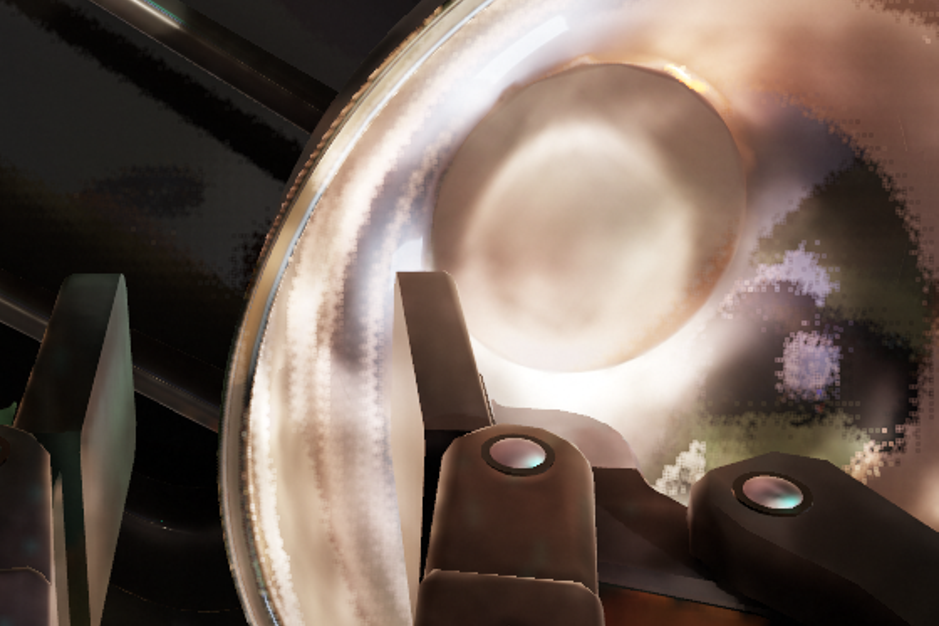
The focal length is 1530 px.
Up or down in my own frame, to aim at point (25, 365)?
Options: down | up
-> down
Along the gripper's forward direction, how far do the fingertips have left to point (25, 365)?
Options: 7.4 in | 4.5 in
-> 4.5 in
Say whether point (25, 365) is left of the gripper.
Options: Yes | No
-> Yes
